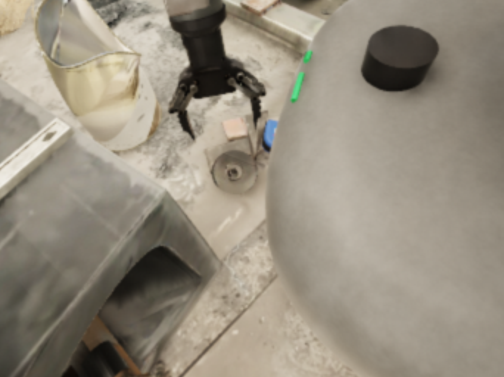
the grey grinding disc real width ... 81 mm
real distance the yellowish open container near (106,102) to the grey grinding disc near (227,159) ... 234 mm
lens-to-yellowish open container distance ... 534 mm
